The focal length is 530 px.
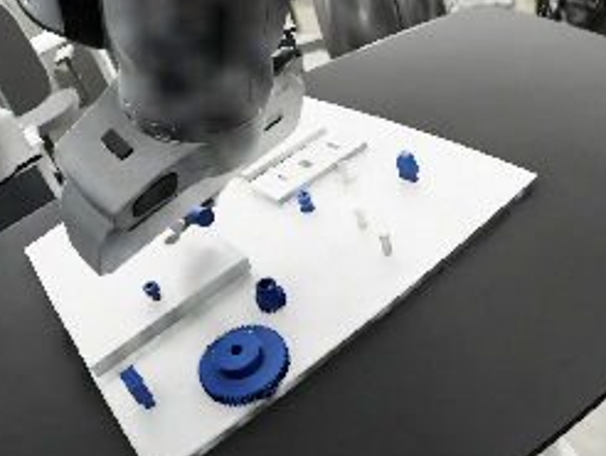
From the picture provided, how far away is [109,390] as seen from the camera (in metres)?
0.357

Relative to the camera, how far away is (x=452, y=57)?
0.678m

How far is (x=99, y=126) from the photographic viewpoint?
0.282 meters

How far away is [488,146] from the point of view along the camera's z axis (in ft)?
1.628

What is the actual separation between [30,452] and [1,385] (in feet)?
0.313

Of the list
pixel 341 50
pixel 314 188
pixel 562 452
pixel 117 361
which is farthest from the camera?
pixel 341 50

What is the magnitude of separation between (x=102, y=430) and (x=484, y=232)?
323 millimetres

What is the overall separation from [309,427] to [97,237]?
6.74 inches

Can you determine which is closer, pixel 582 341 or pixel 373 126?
pixel 582 341

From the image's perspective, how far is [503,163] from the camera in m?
0.458

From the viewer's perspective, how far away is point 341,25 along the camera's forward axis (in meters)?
2.062

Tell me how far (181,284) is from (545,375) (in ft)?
0.903

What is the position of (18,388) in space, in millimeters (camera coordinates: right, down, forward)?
(-239, 132, 390)

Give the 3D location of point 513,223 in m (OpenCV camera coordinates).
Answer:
(0.168, -0.008, 0.406)

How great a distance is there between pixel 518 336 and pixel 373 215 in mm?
164

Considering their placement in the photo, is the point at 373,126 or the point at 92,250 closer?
the point at 92,250

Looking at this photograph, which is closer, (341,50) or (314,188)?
(314,188)

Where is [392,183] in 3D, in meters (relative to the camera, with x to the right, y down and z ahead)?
(0.080, -0.040, 0.472)

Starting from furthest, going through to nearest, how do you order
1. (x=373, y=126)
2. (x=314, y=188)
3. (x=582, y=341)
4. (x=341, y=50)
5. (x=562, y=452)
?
(x=341, y=50)
(x=562, y=452)
(x=373, y=126)
(x=314, y=188)
(x=582, y=341)

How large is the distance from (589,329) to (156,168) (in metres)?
0.283

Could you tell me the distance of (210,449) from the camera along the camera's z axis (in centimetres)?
30.8

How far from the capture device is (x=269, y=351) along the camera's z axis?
1.117 feet

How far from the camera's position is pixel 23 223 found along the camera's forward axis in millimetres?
633
